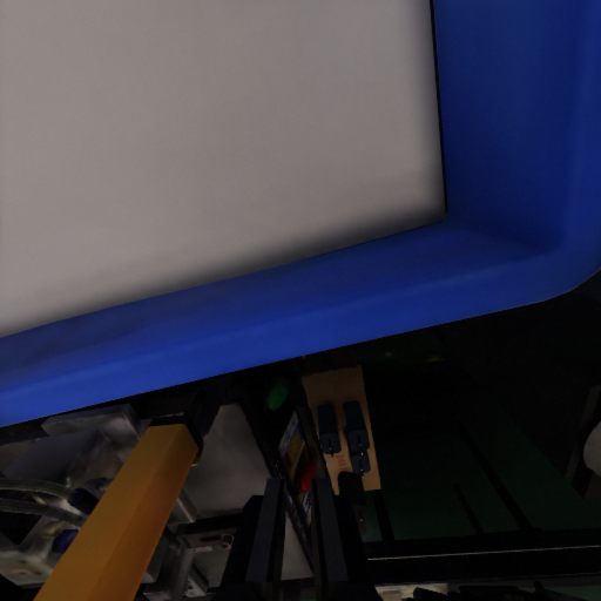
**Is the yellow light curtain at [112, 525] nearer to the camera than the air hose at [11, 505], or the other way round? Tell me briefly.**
That would be the yellow light curtain.

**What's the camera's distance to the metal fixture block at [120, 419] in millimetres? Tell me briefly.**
I'd estimate 248 mm.

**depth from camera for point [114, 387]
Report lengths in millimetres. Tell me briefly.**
116 mm, roughly.

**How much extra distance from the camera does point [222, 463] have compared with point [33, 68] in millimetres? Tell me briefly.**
Roughly 152 mm.

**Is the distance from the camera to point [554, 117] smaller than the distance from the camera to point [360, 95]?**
yes

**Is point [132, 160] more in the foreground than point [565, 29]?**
no

